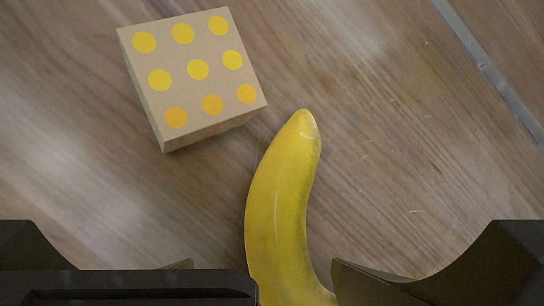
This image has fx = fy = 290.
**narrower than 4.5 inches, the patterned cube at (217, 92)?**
Yes.

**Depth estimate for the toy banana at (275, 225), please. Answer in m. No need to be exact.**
0.17

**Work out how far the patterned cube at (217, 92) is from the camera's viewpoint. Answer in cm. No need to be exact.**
14

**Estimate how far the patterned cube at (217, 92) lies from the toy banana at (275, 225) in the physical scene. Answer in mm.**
82

